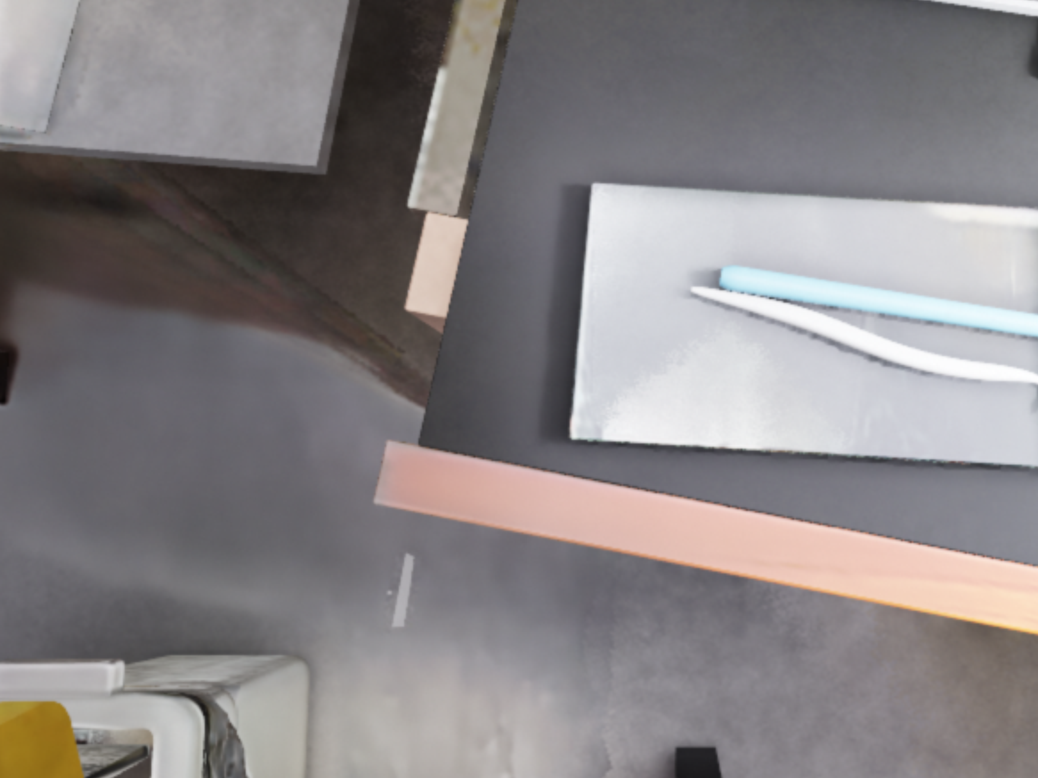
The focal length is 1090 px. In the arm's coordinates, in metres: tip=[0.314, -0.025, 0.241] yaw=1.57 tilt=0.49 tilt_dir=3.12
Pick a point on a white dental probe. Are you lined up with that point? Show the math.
White dental probe: at (857, 339)
Where the gripper would land: (642, 544)
Gap right in the picture ≈ 0.075 m
Gap up in the picture ≈ 0.072 m
Picture right, in the arm's axes = (cos(yaw), sin(yaw)) = (cos(1.57), sin(1.57)) = (0.001, 1.000)
Picture up, in the arm's axes = (-sin(yaw), cos(yaw)) = (-1.000, 0.001)
Move = gap right × picture right + gap up × picture up = 0.075 × (0.001, 1.000) + 0.072 × (-1.000, 0.001) = (-0.072, 0.075) m
Goal = tip + move = (0.314, -0.025) + (-0.072, 0.075) = (0.242, 0.050) m
Length of the move = √((-0.072)² + 0.075²) = 0.104 m
Lined up (within 0.02 m)? 0.104 ≥ 0.02, so no
